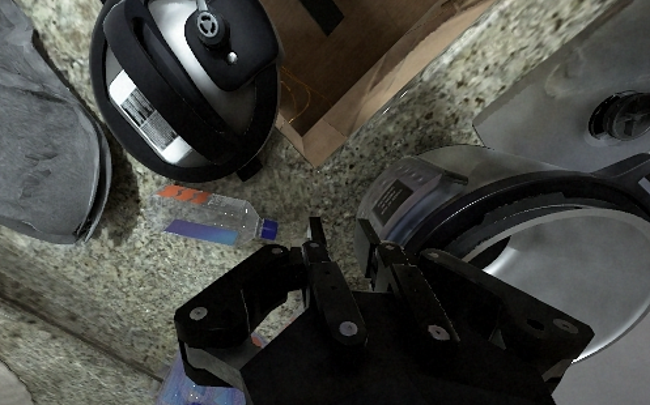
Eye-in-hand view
what depth is the black sink stopper at pixel column 621, row 120 at
In inches, please. Round it. Tell me briefly.
The black sink stopper at pixel column 621, row 120 is at a depth of 22 in.
what depth is the water bottle at pixel column 170, row 208 at
In inches, please. Round it. Tell me briefly.
The water bottle at pixel column 170, row 208 is at a depth of 13 in.
what depth is the cooker lid at pixel column 190, row 75 at
In inches, please. Round it. Tell me briefly.
The cooker lid at pixel column 190, row 75 is at a depth of 11 in.
what depth is point column 403, row 340 at
In inches, please. Round it. Tell me briefly.
Point column 403, row 340 is at a depth of 3 in.
what depth is point column 17, row 213 at
In inches, please. Round it. Tell me briefly.
Point column 17, row 213 is at a depth of 12 in.
what depth is point column 612, row 63 at
In inches, please. Round it. Tell me briefly.
Point column 612, row 63 is at a depth of 22 in.
In this picture, how far from the camera is point column 454, row 154? In inches, please. Round it. Tell me briefly.
Relative to the camera, point column 454, row 154 sits at a depth of 12 in.
